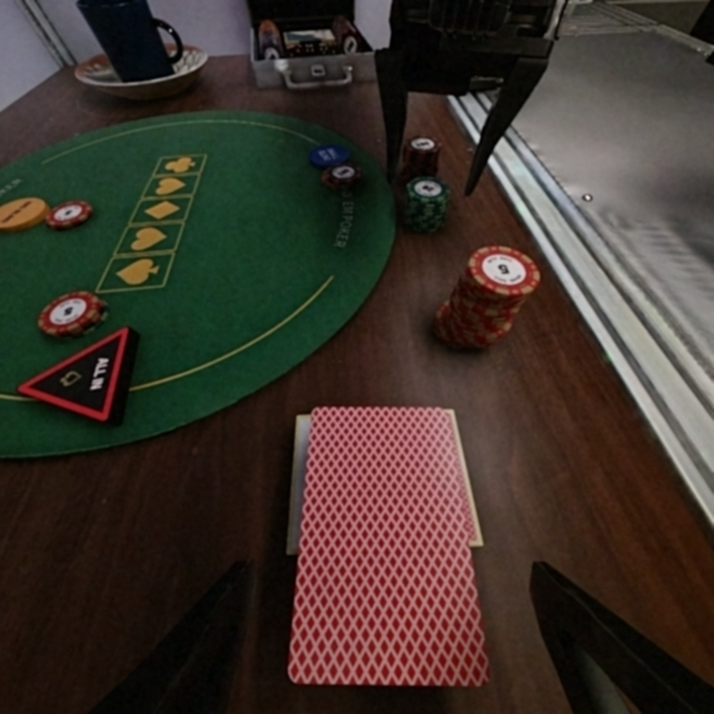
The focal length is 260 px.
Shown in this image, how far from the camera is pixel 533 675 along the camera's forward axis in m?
0.115

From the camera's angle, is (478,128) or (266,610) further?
(478,128)

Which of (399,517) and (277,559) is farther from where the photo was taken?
(277,559)

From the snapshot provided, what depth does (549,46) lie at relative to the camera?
16.5 centimetres

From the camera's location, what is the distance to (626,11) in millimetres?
672

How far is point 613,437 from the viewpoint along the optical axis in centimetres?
16.5

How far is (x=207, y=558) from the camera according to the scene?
0.441 feet

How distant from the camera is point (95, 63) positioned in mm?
437

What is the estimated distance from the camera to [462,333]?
0.177 metres

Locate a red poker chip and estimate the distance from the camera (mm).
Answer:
(74, 318), 194 mm

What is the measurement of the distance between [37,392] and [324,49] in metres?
0.679

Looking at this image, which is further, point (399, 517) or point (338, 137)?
point (338, 137)

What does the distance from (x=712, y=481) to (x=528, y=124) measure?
44.3 centimetres

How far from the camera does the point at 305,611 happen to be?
0.089m

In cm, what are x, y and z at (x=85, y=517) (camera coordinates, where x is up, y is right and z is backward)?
(-8.7, -14.7, -14.3)

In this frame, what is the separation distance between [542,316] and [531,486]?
0.433ft

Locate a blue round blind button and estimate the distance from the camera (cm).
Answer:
(337,152), 31.9 cm

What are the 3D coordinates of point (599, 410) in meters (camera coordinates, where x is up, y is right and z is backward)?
(-0.035, 0.159, -0.174)

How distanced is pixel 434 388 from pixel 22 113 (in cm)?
73.2
